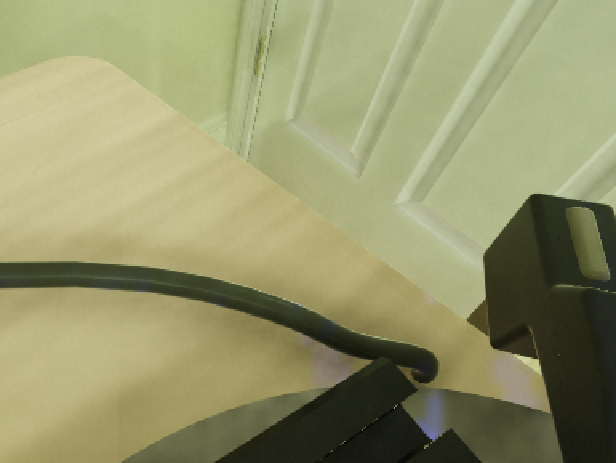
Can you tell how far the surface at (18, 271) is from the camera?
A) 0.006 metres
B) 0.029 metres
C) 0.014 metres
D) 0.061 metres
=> D) 0.061 metres
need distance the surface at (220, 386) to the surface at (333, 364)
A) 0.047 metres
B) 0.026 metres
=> B) 0.026 metres
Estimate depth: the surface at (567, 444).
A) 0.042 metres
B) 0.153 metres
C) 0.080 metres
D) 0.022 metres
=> C) 0.080 metres
